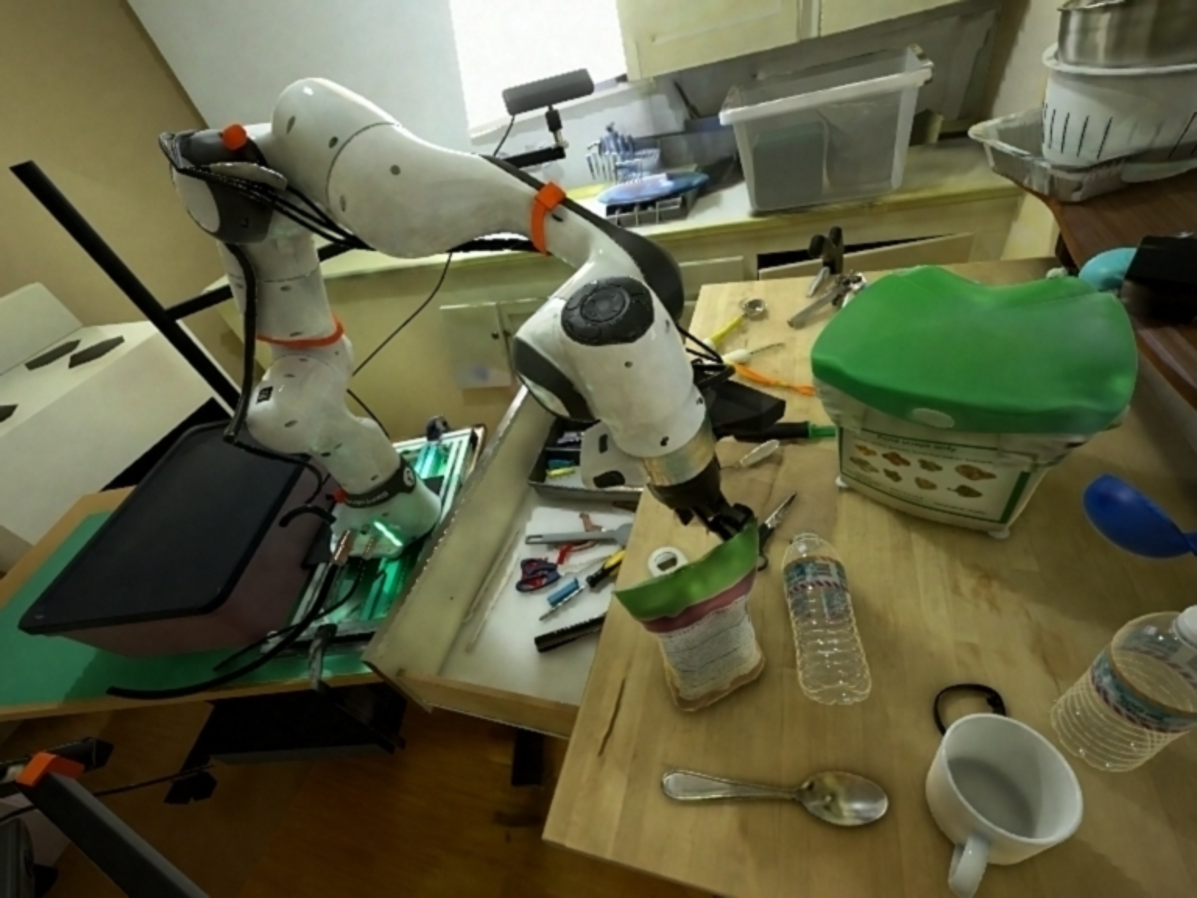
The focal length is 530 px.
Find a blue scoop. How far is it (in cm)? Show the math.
Position in the image: (1130, 530)
Edge pixels: (1122, 548), (1154, 503)
Span in pixels = sqrt((1154 - 1122)**2 + (548 - 503)**2) = 55 px
Physical span ~ 4.3 cm
Distance = focal length * physical span / span in pixels = 530 * 4.3 / 55 = 41.4 cm
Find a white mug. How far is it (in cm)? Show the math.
Position in the image: (995, 769)
Edge pixels: (938, 824), (1058, 751)
Span in pixels = sqrt((1058 - 938)**2 + (824 - 751)**2) = 140 px
Physical span ~ 10.9 cm
Distance = focal length * physical span / span in pixels = 530 * 10.9 / 140 = 41.3 cm
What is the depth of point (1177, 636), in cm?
33.7
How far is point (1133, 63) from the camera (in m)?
0.69
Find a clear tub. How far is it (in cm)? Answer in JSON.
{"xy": [856, 108], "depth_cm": 118.4}
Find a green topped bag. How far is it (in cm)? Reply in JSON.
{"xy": [703, 625], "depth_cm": 46.7}
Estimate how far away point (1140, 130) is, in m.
0.72
